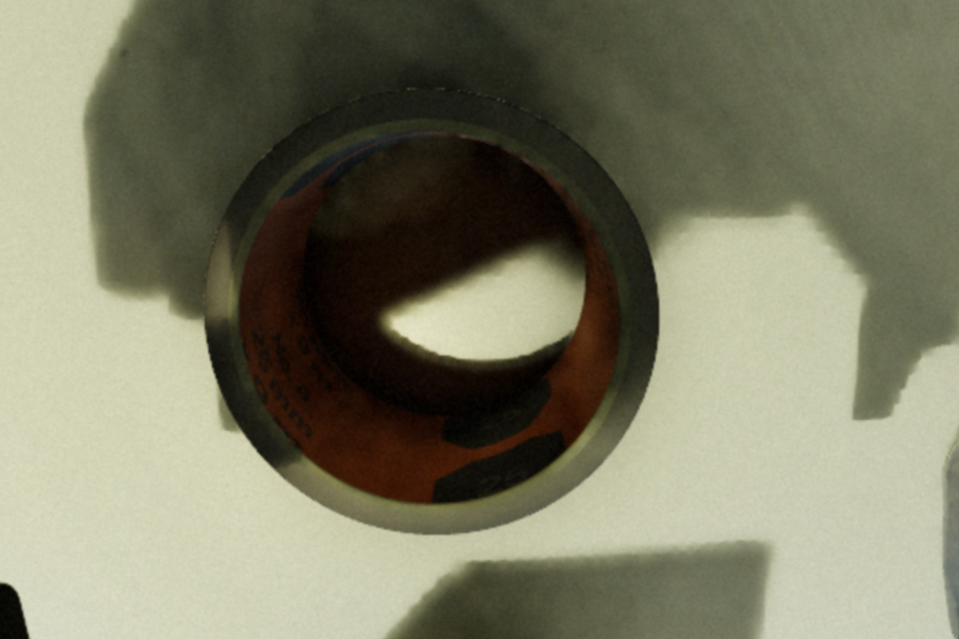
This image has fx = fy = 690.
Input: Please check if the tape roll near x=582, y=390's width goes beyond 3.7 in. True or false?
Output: False.
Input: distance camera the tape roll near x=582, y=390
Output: 76 mm.
